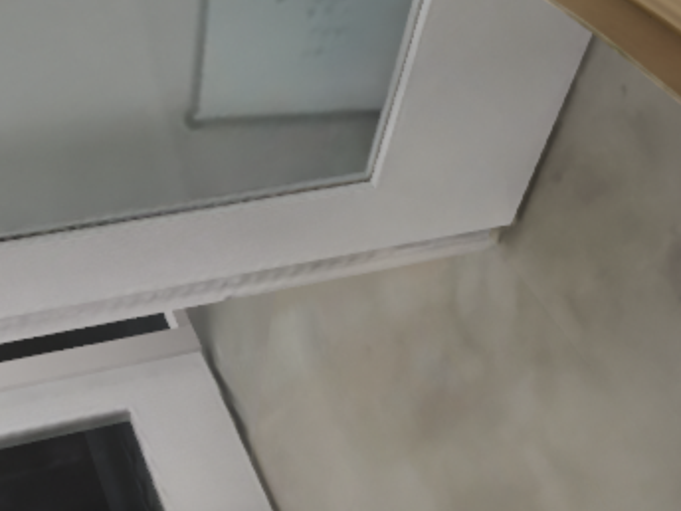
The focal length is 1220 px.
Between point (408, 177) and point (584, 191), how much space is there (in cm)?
28.8

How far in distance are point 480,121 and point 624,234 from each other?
0.29 m

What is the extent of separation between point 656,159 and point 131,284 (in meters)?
0.83

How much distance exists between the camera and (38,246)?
1.79m

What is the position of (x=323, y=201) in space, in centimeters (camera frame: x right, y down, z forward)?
(-2.8, -8.9, 197.8)

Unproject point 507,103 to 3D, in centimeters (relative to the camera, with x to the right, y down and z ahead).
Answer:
(26.7, -24.4, 197.3)

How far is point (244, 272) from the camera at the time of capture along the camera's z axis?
2041 millimetres

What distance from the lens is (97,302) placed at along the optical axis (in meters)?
2.03

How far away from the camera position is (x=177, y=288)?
2088mm

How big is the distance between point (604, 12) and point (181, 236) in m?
1.63

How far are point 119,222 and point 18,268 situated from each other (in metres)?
0.17

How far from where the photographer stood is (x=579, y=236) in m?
2.07

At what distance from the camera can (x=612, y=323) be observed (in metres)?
2.03

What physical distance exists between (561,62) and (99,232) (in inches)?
30.38

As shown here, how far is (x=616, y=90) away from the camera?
1907mm

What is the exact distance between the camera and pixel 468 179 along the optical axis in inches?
82.17

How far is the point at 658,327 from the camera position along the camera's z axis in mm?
1923

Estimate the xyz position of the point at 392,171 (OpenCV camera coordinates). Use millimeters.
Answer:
(85, -137, 1990)
